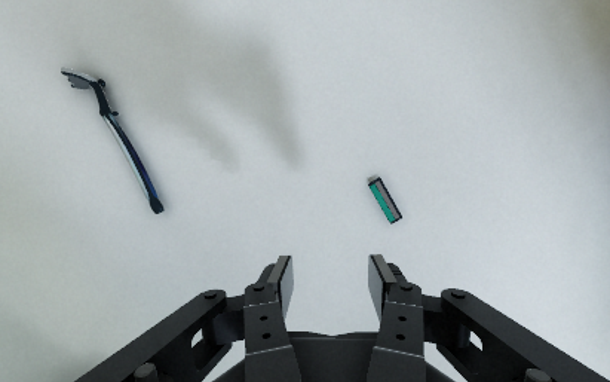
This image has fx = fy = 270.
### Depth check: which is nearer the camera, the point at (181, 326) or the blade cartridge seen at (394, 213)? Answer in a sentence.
The point at (181, 326) is closer.

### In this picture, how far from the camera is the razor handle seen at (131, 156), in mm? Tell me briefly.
Depth: 232 mm.

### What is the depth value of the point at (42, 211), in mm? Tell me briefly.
Around 259 mm.

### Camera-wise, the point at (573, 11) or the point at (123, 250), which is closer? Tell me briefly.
Going with the point at (573, 11).

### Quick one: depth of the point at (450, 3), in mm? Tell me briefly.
About 205 mm.

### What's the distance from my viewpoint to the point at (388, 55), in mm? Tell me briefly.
Roughly 213 mm from the viewpoint.

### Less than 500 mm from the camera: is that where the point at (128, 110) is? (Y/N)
Y

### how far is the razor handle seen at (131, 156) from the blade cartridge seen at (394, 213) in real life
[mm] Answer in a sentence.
It's about 218 mm.

